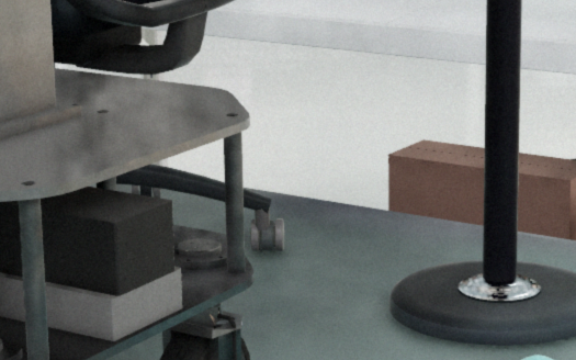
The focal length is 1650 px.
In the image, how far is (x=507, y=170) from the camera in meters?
2.280

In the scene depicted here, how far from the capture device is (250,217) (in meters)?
2.841

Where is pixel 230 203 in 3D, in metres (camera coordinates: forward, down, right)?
(1.814, 0.026, -0.062)

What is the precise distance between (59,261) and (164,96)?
30.5cm

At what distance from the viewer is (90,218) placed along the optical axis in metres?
1.631

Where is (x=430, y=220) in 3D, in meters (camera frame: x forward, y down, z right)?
(2.806, 0.068, 0.242)

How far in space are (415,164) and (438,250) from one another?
764 millimetres

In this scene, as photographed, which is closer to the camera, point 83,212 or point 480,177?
point 83,212

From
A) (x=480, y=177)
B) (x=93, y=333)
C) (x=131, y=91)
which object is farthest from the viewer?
(x=480, y=177)

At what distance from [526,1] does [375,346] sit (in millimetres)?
898

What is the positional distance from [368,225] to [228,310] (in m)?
0.466

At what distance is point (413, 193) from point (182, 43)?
1.099 metres

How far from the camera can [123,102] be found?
1.868m

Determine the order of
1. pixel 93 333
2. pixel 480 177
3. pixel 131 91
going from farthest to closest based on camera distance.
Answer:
pixel 480 177
pixel 131 91
pixel 93 333

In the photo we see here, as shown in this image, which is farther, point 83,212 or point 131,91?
point 131,91

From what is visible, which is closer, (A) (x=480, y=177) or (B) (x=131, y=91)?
(B) (x=131, y=91)

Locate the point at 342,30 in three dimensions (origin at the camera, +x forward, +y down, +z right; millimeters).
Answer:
(2829, -257, 94)

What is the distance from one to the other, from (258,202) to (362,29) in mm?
391

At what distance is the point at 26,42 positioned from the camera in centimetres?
174.2

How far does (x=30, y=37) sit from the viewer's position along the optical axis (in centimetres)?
174.6

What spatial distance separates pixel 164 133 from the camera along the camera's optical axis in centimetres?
172.0

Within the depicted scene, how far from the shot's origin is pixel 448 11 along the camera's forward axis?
2.846m

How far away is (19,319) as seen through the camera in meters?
1.702
